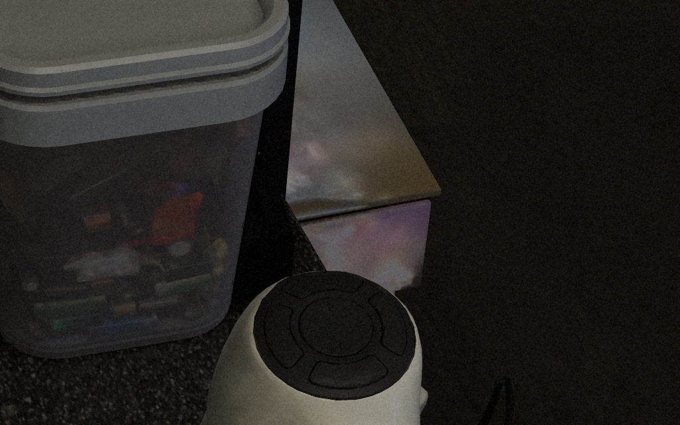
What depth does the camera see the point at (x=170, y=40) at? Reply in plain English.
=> Roughly 140 cm.
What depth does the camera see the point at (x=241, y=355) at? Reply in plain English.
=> Roughly 102 cm.
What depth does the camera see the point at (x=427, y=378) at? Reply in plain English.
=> Roughly 276 cm.
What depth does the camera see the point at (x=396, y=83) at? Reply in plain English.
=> Roughly 316 cm.
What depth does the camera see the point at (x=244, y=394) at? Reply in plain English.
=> Roughly 102 cm.
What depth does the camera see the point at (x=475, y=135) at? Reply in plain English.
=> Roughly 309 cm.
